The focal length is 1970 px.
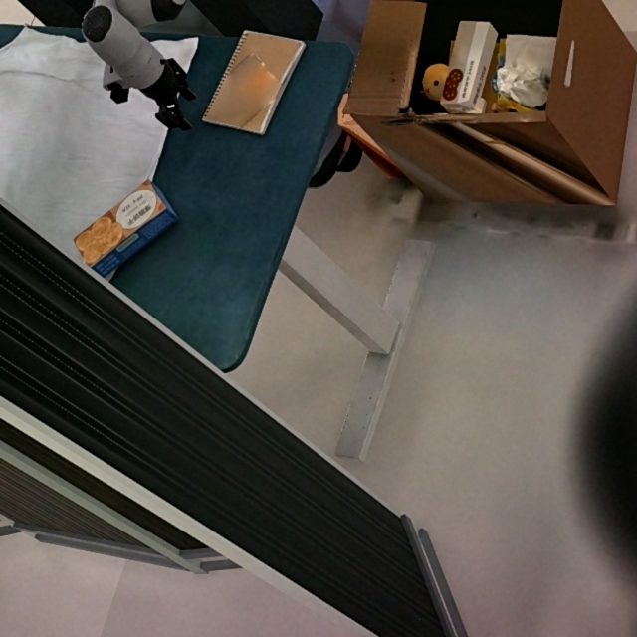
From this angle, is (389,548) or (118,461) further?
(389,548)

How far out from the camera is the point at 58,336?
2967 mm

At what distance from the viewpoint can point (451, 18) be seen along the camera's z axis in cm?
444.2

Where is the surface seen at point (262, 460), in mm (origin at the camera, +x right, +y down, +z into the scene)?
(-100, 252, 3506)

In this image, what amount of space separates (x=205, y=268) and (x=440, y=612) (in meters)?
0.846

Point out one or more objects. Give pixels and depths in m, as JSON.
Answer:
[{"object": "brown spiral notebook", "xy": [273, 68], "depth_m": 3.958}, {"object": "folding screen", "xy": [124, 425], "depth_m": 3.023}]

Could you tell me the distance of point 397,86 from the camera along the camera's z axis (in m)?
4.244

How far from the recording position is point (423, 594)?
13.016 feet

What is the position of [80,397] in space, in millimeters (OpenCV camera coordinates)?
(-353, 117, 2924)

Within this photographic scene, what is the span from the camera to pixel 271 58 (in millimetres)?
3972

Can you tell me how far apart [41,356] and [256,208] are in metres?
1.032

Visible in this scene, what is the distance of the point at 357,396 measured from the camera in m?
4.427

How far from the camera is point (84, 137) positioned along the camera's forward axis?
13.597 feet

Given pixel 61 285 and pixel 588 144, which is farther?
pixel 588 144

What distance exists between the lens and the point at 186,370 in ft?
11.123

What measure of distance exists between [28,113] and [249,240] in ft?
2.387

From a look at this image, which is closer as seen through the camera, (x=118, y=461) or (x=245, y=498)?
(x=118, y=461)

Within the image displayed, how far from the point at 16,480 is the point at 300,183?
901 millimetres
